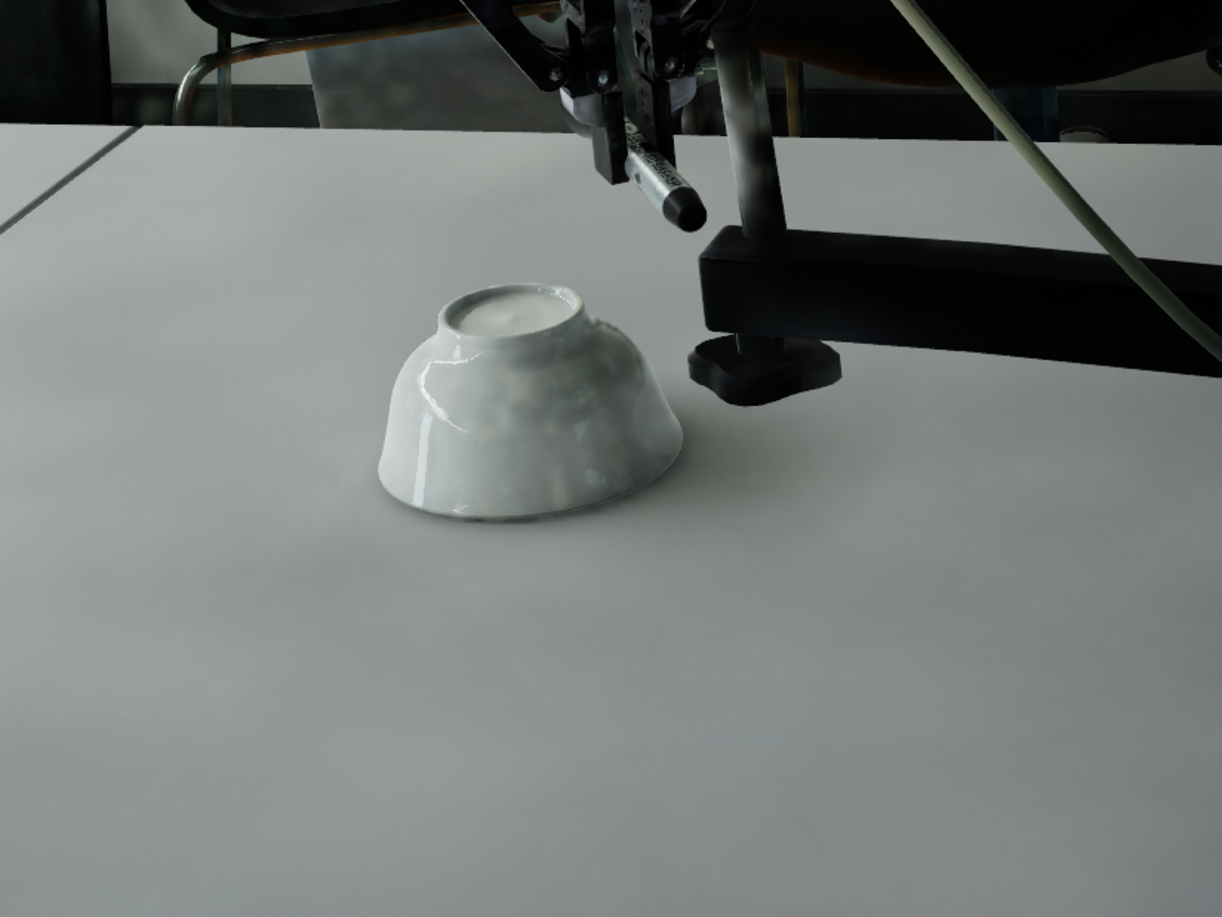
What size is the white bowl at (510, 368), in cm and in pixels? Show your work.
Real size ≈ 11.2 cm
Opposite edges: (391, 401), (666, 401)
Size in pixels = 666 − 391 = 275 px
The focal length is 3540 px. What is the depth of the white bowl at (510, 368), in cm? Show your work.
Depth = focal length × real size ÷ size in pixels = 3540 × 11.2 ÷ 275 = 144.2 cm
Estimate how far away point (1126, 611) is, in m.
1.28
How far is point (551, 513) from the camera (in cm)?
140.7
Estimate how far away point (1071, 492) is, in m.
1.37
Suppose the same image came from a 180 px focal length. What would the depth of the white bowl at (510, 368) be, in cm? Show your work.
Depth = focal length × real size ÷ size in pixels = 180 × 11.2 ÷ 275 = 7.3 cm
